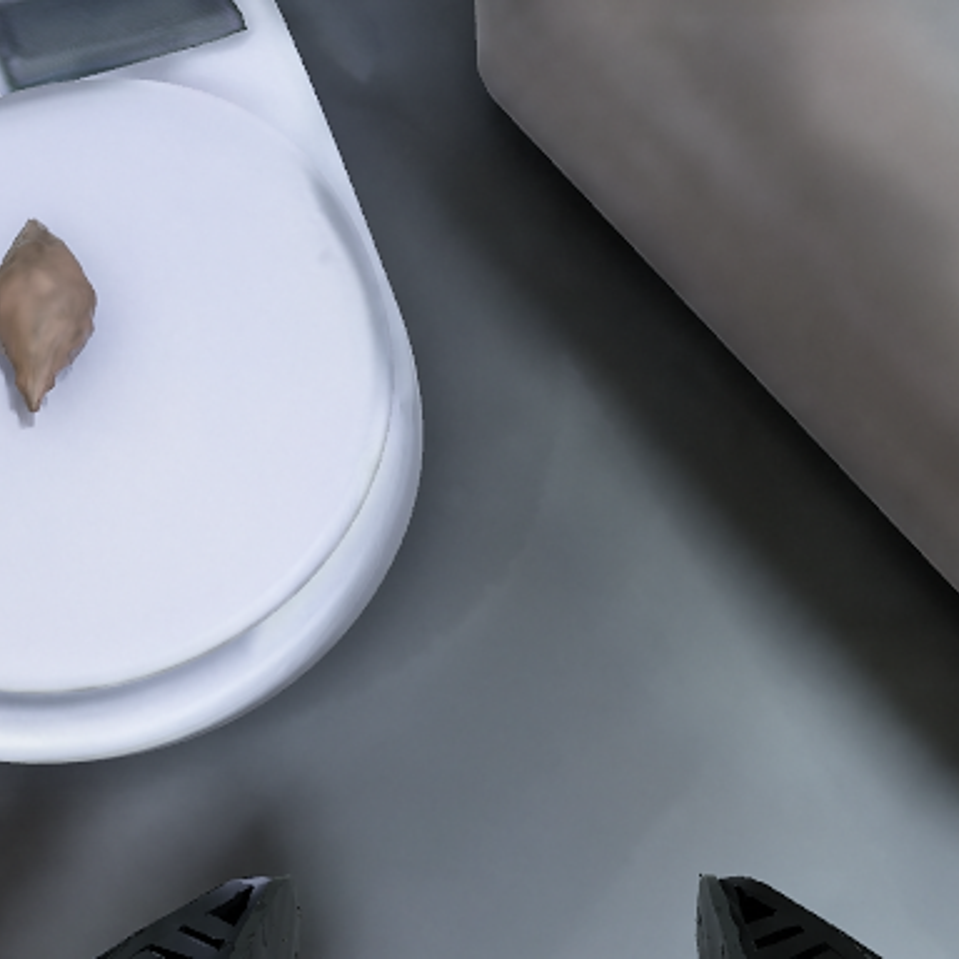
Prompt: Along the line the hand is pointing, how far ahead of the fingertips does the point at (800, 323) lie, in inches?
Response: ~6.9 in

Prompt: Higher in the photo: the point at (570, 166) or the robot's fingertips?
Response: the point at (570, 166)

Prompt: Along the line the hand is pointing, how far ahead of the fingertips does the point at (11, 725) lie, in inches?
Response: ~4.1 in

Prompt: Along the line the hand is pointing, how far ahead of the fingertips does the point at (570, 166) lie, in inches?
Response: ~9.5 in

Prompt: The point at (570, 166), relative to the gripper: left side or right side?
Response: right

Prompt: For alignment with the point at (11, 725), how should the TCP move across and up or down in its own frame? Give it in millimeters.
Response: left 101 mm, then down 55 mm

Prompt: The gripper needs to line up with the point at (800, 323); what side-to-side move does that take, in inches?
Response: right 2.5 in

